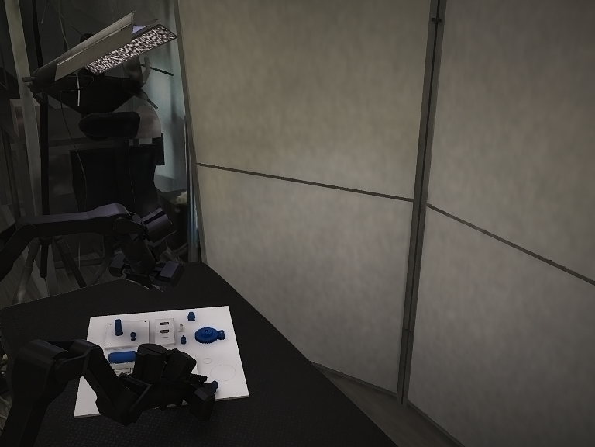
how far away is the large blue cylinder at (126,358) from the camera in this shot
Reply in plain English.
The large blue cylinder at (126,358) sits about 4.4 ft away.
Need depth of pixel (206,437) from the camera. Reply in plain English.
Close to 3.8 ft.
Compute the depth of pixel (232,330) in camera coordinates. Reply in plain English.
Depth: 4.9 ft.
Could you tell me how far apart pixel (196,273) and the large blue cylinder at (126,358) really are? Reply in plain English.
I'd say 1.6 ft.
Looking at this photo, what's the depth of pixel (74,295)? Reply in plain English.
Somewhere near 5.3 ft.
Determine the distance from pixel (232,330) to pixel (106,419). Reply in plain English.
About 1.4 ft.
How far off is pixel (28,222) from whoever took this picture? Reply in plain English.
It's about 3.7 ft away.
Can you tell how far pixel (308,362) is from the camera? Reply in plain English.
Close to 4.6 ft.
